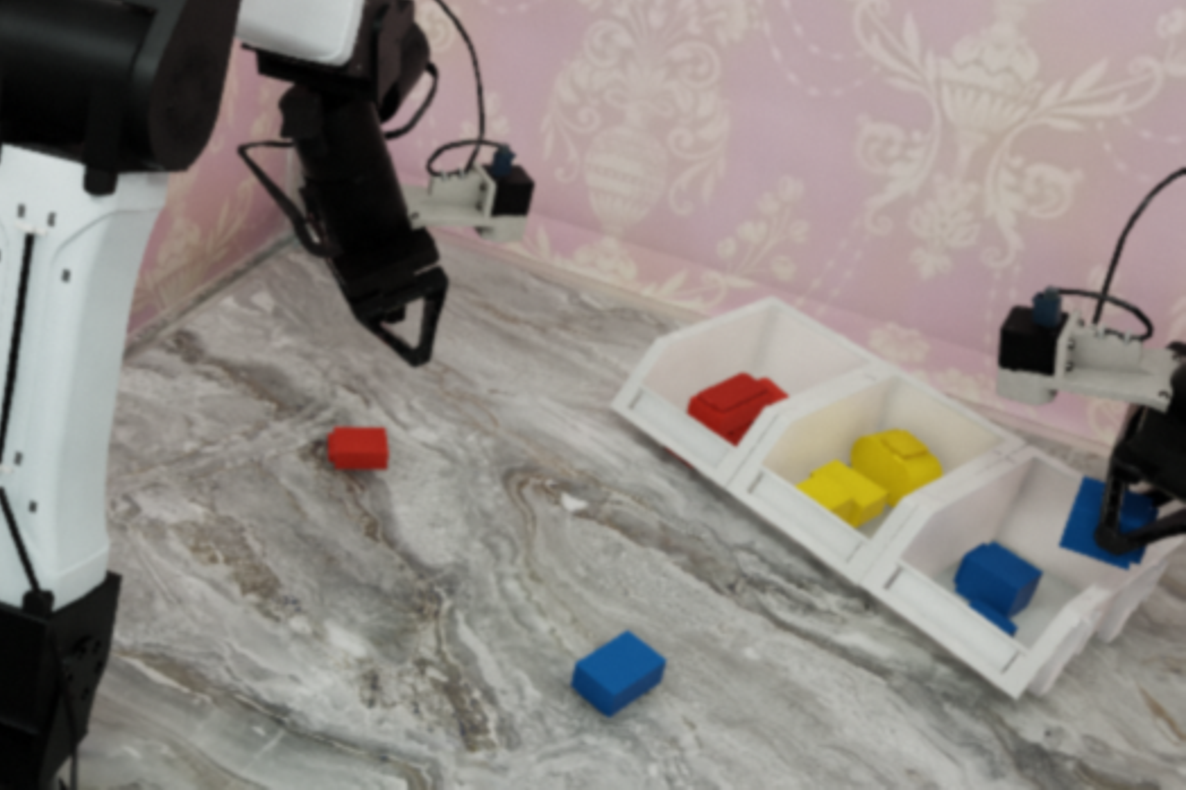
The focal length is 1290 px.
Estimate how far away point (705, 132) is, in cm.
113.8
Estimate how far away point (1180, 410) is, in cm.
67.7
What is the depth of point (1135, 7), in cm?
94.9
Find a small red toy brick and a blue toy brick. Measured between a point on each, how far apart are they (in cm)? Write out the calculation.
Small red toy brick: pixel (365, 449), depth ≈ 93.9 cm
Blue toy brick: pixel (1003, 589), depth ≈ 86.5 cm
Offset in the image plane ≈ 44.3 cm
Depth offset = 93.9 - 86.5 = 7.4 cm
Straight-line distance = √(offset in the image plane² + depth offset²) = √(44.3² + 7.4²) = 44.9 cm
